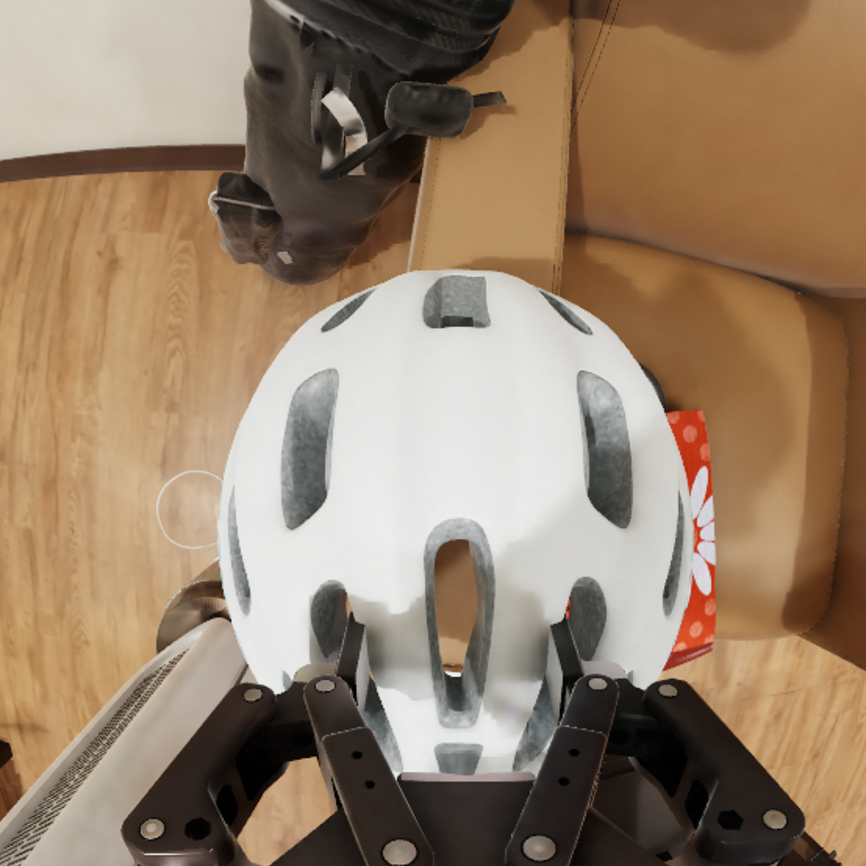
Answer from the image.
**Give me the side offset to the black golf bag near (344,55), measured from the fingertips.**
8.2cm left

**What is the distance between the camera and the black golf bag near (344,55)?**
~34.1cm

